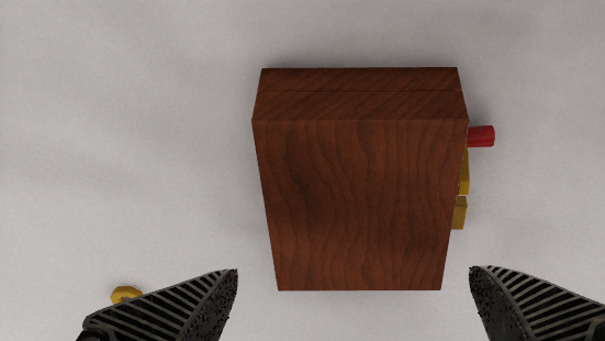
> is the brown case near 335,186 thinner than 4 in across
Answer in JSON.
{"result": true}
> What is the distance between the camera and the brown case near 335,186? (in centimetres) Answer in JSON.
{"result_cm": 18.6}
